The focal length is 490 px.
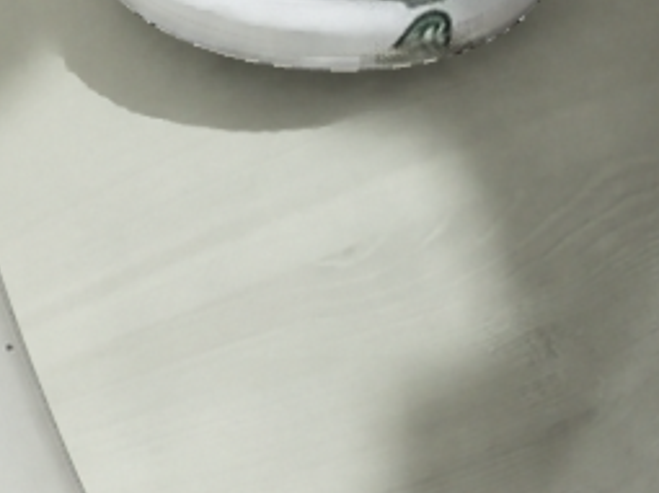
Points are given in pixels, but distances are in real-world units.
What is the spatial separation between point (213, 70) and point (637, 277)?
20.3 centimetres

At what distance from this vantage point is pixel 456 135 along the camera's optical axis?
0.195 metres

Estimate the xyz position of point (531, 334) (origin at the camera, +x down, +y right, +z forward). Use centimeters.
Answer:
(3.2, 8.5, 19.1)

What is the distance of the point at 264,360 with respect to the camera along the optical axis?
7.47 inches

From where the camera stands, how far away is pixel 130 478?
186 millimetres

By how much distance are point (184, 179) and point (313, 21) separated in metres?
0.085

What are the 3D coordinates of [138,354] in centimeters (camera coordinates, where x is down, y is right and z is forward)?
(4.5, -8.0, 18.9)

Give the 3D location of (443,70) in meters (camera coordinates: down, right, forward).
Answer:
(-0.074, 0.051, 0.197)

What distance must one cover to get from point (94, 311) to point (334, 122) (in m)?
0.129

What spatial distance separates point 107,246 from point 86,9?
120 mm

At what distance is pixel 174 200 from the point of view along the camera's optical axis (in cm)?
19.3

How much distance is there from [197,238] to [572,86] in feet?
0.587

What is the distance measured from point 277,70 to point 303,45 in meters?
0.043

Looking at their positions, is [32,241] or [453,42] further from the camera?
[32,241]

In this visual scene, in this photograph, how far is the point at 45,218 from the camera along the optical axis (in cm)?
19.2

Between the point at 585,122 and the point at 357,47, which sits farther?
the point at 585,122

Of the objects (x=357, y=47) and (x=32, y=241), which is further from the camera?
(x=32, y=241)

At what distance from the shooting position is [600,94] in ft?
0.647

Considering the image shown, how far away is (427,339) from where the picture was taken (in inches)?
7.51

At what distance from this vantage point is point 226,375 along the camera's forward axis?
0.621 feet

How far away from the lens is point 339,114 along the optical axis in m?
0.195
